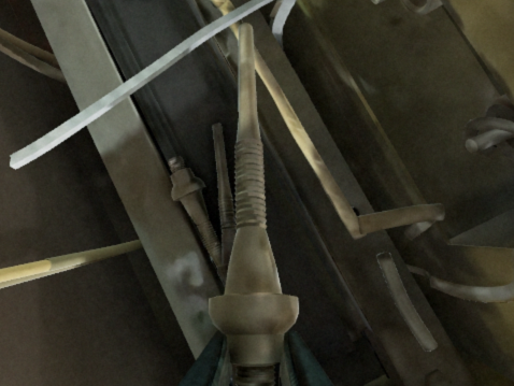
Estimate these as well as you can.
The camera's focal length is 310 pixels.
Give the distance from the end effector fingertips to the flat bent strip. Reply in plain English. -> The distance separating the flat bent strip from the fingertips is 0.158 m.
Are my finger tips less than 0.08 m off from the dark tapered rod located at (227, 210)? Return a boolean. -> False
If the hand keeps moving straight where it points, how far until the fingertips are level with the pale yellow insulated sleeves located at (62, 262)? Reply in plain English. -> The approach-axis offset between the TCP and the pale yellow insulated sleeves located at (62, 262) is 0.079 m.
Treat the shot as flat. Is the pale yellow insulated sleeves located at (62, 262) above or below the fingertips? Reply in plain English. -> The pale yellow insulated sleeves located at (62, 262) appears above the fingertips in the shot.
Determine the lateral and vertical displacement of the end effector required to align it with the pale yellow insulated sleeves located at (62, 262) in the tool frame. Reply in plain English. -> Aligning the claw with the pale yellow insulated sleeves located at (62, 262) in the tool frame takes 0.111 m left and 0.022 m down.
